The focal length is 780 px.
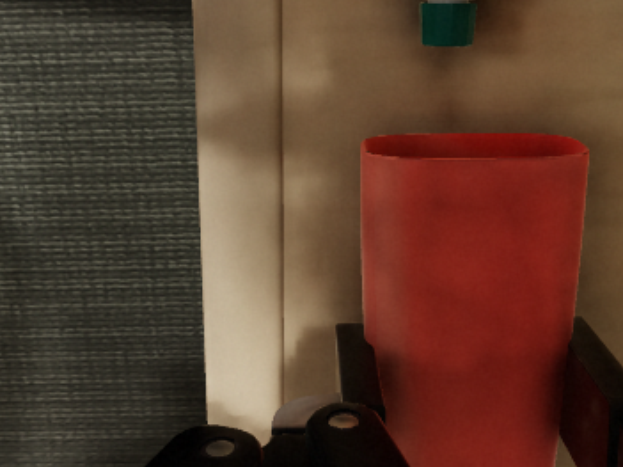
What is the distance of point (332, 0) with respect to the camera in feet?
0.530

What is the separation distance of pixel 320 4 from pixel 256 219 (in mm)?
50

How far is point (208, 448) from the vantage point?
0.116 meters

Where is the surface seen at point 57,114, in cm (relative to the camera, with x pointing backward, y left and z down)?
(-88.2, 28.3, -13.5)

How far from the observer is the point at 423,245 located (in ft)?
0.462

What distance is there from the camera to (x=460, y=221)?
0.139 metres

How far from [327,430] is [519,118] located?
0.281 ft

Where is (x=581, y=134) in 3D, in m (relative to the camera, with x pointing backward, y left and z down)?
(-0.169, -0.060, -0.022)

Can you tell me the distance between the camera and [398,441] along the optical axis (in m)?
0.157

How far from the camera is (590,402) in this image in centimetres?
14.0

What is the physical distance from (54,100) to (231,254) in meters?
0.761

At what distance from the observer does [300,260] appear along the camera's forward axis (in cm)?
18.3

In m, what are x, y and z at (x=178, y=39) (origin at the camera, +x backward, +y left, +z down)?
(-0.846, 0.145, -0.212)

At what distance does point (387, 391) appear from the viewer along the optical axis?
154mm

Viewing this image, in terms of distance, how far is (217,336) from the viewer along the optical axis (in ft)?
0.619

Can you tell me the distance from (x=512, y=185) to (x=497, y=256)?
0.045 feet

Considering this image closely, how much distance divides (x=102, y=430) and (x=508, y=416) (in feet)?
3.093
